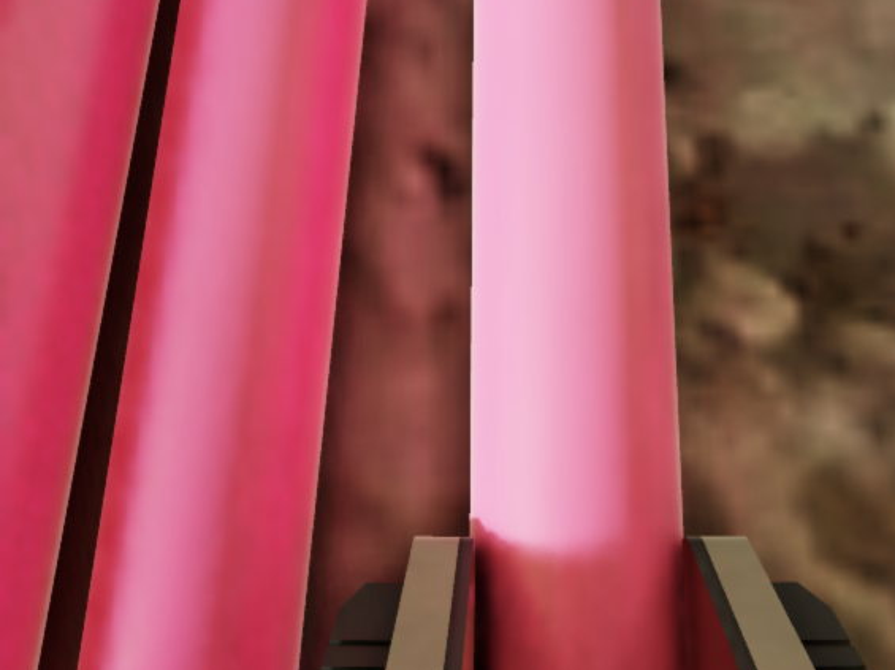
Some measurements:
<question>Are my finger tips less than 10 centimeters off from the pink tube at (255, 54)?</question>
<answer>yes</answer>
